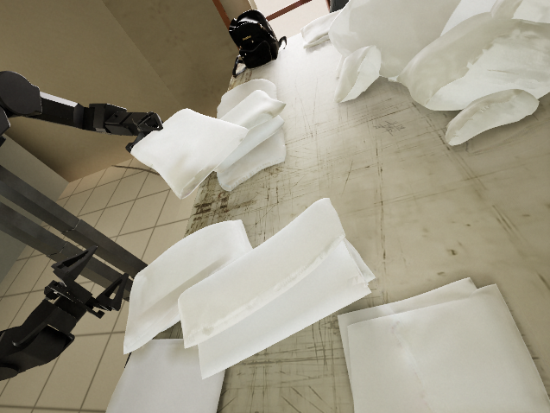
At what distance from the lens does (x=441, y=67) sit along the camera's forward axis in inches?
33.48

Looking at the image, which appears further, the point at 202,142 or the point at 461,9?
the point at 461,9

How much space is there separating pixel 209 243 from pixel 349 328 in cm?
42.6

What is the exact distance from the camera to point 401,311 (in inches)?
24.46

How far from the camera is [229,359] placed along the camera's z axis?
0.539 metres

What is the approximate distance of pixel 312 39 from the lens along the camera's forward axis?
1.608m

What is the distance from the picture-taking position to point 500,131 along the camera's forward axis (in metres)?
0.813

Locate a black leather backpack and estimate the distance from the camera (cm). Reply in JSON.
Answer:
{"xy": [256, 27], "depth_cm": 160.6}

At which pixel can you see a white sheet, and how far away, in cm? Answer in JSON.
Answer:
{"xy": [268, 147], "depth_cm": 120.8}

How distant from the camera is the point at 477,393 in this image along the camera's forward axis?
0.479m

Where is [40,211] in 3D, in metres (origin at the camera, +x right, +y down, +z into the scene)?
(-0.762, 0.015, 1.011)

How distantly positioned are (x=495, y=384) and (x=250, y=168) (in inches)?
36.19

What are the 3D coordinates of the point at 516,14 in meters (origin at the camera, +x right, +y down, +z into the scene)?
(0.600, -0.476, 0.770)

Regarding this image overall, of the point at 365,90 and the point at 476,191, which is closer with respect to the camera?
the point at 476,191

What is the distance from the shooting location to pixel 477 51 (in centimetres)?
77.7

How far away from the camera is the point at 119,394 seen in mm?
747

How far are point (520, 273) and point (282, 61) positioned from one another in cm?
147.6

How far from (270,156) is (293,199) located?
0.250 meters

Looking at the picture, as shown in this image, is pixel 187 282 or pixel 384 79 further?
pixel 384 79
